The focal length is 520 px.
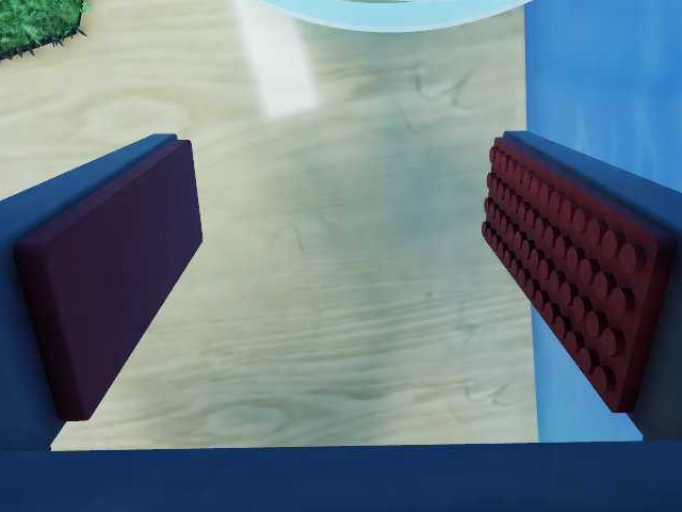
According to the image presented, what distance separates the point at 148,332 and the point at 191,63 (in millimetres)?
167

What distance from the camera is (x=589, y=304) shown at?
0.208ft

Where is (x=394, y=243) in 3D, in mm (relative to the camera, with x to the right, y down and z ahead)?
(33, -8, 317)

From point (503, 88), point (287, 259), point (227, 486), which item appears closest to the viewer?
point (227, 486)

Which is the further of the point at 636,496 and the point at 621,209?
the point at 621,209

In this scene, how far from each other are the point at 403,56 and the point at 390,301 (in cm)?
14.7

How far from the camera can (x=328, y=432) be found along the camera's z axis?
36.7cm

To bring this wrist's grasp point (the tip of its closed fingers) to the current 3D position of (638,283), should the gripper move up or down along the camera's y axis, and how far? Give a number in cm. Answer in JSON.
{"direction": "down", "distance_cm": 1.7}

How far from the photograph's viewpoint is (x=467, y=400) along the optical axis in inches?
14.27

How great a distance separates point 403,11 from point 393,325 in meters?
0.206

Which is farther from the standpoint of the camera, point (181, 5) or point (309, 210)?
point (309, 210)

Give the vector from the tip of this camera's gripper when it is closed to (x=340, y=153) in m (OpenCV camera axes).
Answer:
(0.000, -0.044, 0.188)

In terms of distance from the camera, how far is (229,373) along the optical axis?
34.6 centimetres

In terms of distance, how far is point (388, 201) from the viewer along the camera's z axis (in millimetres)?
307

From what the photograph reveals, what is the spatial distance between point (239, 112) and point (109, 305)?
23.9cm

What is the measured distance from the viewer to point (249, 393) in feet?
1.156

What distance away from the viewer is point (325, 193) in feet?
0.998

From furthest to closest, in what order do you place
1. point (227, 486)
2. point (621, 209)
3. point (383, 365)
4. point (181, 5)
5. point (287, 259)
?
point (383, 365) → point (287, 259) → point (181, 5) → point (621, 209) → point (227, 486)

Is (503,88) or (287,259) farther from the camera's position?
(287,259)

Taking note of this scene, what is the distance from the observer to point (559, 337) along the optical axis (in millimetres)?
70

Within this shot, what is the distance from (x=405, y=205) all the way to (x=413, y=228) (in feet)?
0.052

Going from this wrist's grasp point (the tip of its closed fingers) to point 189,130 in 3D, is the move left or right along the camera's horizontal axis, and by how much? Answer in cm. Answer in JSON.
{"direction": "left", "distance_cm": 8.4}

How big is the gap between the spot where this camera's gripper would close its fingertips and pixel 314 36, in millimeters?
194

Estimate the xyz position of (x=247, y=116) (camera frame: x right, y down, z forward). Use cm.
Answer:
(-5.2, -7.7, 28.7)

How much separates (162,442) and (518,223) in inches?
13.55

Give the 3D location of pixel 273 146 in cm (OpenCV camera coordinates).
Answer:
(-3.8, -6.2, 29.3)

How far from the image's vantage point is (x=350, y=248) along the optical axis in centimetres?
31.7
